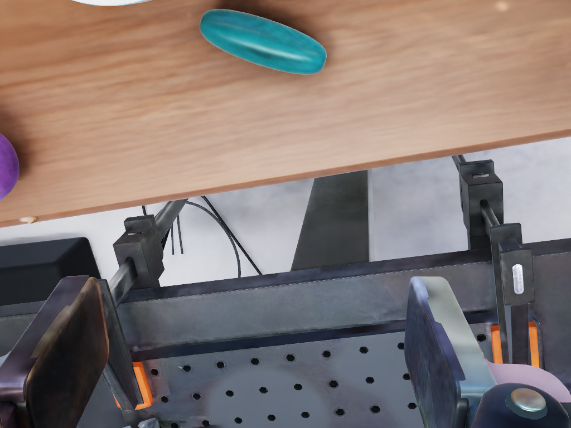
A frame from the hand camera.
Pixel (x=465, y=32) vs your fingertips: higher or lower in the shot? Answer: Higher
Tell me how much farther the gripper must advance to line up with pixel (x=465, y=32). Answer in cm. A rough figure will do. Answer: ~20 centimetres
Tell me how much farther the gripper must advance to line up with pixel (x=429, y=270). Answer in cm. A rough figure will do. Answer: ~21 centimetres
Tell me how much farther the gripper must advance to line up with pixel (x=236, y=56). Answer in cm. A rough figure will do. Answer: ~20 centimetres
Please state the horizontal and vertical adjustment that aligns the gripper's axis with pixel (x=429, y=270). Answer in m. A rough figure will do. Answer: 0.10 metres to the right, 0.11 metres down
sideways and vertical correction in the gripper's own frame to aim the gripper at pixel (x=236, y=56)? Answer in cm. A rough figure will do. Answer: 2 centimetres to the left, 3 centimetres up
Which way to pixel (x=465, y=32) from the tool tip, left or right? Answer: Right
